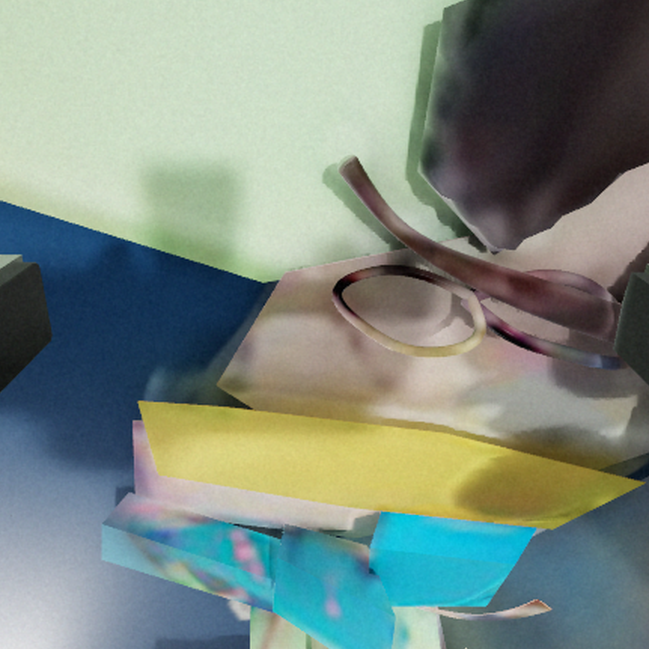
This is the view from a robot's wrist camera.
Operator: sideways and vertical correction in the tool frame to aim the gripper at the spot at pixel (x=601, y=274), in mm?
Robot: 90 mm right; 32 mm down
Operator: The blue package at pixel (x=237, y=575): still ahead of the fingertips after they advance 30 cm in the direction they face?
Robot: no
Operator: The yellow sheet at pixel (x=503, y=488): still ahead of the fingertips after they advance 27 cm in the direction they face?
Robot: no
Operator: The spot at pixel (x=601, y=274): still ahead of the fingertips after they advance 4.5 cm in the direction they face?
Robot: yes
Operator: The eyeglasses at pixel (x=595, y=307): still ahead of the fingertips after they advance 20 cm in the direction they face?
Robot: no
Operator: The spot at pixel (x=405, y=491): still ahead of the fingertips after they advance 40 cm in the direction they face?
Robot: no
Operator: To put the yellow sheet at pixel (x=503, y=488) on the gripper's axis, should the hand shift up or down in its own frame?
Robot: down
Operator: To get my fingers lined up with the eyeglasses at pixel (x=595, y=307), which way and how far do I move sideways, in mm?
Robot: 87 mm right
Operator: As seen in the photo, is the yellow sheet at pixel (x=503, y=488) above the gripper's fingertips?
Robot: no
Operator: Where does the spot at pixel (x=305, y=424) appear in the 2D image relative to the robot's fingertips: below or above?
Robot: below
